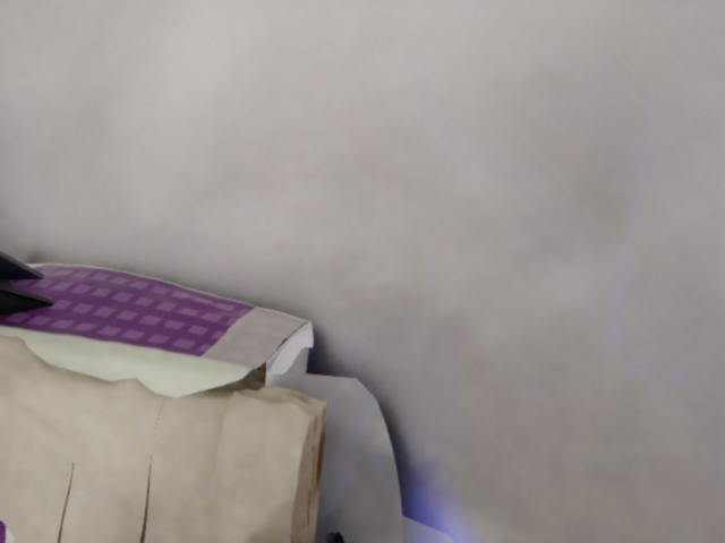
Tell me if the surface at (357, 344) is beyond 30 cm from the camera.
Nope.
How far does the surface at (634, 516) lie from the point of view of this shot, in cm? No need to be exact.
10 cm.
How far off is the surface at (59, 206) from the surface at (68, 46), in cm? No need to be exact.
3 cm.
